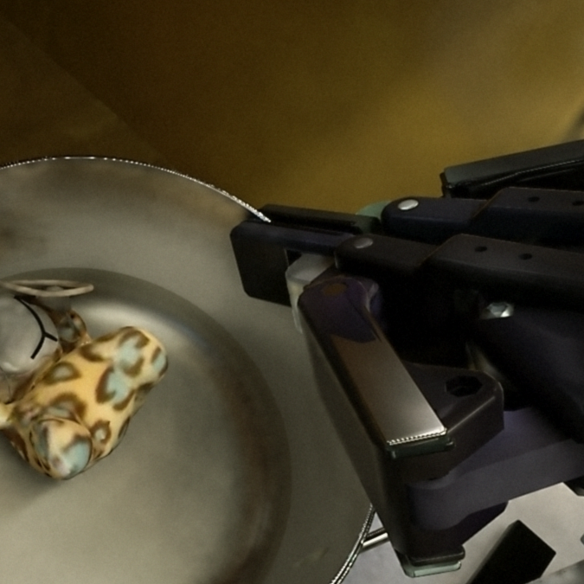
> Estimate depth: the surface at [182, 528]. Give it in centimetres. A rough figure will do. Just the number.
22
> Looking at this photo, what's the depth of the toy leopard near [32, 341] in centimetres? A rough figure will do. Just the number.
20
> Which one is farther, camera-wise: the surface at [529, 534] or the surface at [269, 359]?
surface at [529, 534]
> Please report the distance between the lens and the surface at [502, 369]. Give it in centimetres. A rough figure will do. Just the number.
15
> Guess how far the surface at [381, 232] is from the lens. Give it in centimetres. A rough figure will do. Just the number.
20
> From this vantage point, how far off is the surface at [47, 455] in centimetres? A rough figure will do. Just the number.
18
